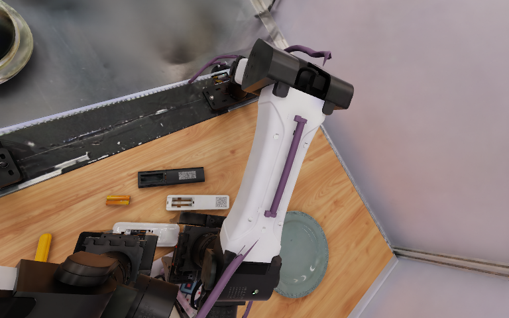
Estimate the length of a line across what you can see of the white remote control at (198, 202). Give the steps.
Physical size ≈ 14.9 cm
Endpoints: (166, 202), (229, 202)
Size in pixels = 229 - 166 = 63 px
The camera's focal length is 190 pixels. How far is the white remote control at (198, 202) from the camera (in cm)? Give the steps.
Distance = focal length · physical size / size in pixels = 190 · 14.9 / 63 = 44.9 cm
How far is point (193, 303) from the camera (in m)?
0.290
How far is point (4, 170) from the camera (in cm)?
36.5
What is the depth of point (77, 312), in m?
0.134
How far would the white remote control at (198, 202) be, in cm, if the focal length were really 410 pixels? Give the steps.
Distance = focal length · physical size / size in pixels = 410 · 14.9 / 63 = 97.0 cm
